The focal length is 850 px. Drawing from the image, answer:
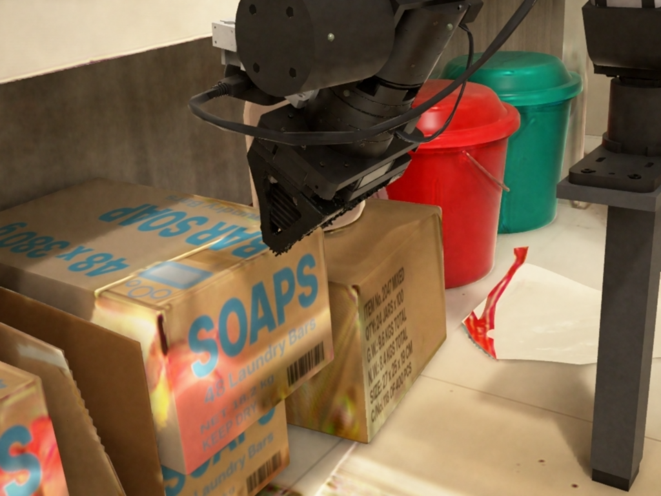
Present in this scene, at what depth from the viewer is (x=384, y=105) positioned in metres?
0.482

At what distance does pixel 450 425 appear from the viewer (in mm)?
990

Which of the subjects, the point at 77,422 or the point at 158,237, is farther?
the point at 158,237

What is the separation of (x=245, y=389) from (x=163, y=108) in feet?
1.480

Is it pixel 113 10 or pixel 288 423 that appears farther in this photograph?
pixel 288 423

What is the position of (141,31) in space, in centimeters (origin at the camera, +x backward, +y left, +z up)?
(-64.5, 14.4, 16.4)

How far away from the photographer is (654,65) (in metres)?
0.686

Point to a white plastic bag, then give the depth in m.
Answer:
(514, 328), 1.168 m

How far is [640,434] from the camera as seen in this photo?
0.859 m

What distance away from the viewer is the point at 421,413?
1017 millimetres

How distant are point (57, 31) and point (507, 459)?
637 millimetres

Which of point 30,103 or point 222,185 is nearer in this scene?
point 30,103

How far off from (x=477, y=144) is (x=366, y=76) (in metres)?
0.812

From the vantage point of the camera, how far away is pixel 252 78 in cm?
42.7

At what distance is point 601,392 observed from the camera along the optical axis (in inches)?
33.09

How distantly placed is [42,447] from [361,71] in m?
0.326

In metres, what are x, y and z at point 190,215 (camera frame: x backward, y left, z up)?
(-0.829, 0.137, 0.032)

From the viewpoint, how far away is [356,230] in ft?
3.413
